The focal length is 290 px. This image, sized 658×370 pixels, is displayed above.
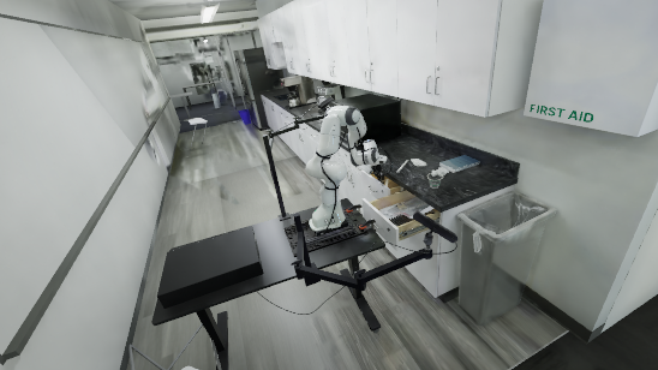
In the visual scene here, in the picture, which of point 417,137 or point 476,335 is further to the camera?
point 417,137

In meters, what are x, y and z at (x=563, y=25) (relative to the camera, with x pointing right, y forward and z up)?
(1.022, 1.240, 0.691)

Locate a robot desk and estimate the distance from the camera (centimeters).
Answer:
(276,251), 169.4 centimeters

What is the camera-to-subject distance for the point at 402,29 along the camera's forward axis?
6.483ft

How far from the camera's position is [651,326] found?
66.87 inches

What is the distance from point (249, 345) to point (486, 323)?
1609mm

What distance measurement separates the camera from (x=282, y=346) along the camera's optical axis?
1967 millimetres

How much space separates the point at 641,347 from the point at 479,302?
0.910 meters

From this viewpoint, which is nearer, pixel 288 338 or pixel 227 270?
pixel 227 270

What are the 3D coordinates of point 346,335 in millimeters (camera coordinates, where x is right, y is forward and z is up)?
(123, 1965, -1022)

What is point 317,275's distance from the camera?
3.577ft

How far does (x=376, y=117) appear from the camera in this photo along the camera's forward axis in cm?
258.0

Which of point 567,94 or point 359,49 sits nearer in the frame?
point 567,94

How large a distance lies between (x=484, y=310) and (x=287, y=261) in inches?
50.59

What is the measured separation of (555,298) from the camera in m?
1.794

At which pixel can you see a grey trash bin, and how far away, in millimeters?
[504,284], 1755 millimeters

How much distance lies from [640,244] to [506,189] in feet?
2.195

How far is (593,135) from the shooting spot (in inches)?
53.75

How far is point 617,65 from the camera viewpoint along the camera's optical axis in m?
1.103

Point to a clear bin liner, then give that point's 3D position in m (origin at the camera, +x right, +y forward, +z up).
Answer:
[515, 204], at (1.172, 1.779, -0.124)
